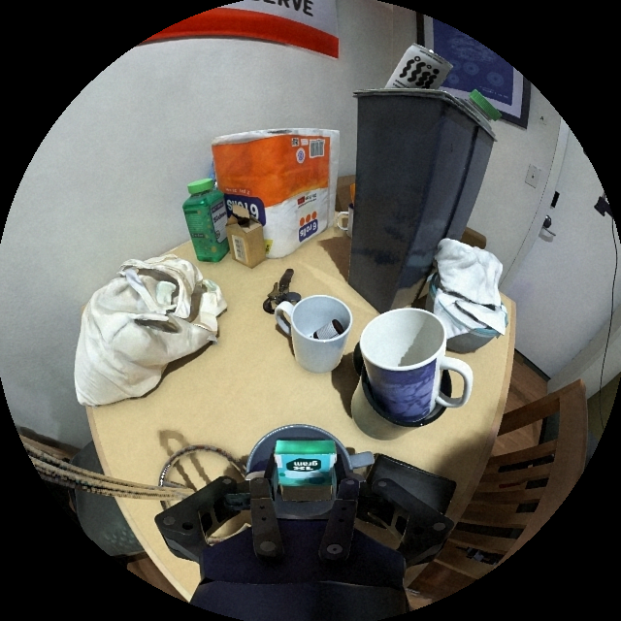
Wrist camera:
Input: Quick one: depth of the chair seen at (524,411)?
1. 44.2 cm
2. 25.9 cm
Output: 2.
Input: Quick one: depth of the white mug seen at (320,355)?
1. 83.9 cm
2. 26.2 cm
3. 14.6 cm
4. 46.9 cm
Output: 2.
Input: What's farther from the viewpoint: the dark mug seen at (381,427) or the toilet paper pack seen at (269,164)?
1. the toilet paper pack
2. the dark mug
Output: 1.
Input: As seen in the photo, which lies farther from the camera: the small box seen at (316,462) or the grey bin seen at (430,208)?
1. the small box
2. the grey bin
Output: 2.
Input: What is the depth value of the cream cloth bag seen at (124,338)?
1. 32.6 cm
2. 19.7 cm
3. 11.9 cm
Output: 2.
